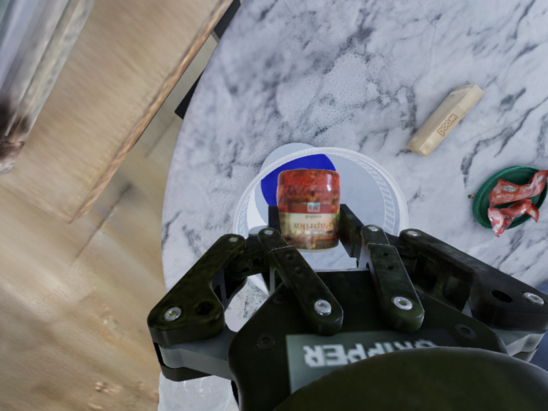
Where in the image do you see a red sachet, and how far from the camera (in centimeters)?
[511,193], 27.9 centimeters

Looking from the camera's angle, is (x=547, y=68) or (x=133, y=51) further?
(x=547, y=68)

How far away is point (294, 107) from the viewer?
0.820ft

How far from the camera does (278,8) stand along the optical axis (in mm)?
217

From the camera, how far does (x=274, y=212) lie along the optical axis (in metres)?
0.153

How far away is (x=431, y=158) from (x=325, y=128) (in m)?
0.135

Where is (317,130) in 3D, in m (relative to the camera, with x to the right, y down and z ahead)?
(0.048, -0.084, 0.260)

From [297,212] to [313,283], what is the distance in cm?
6.9

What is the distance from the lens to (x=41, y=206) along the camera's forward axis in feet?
0.762

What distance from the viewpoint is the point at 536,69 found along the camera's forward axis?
24.3cm

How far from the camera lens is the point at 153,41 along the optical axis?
0.182 m

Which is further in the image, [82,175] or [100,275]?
[100,275]

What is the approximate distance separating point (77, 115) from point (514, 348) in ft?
1.008

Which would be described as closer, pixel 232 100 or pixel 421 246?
pixel 421 246

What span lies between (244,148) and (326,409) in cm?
25.2

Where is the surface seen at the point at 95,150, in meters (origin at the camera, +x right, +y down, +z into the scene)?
(-0.164, -0.050, 0.213)

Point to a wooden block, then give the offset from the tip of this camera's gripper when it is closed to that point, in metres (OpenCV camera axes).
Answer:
(440,118), offset (0.149, -0.099, 0.068)

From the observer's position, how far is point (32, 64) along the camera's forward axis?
0.164m

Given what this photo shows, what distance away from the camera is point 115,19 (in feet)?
0.579
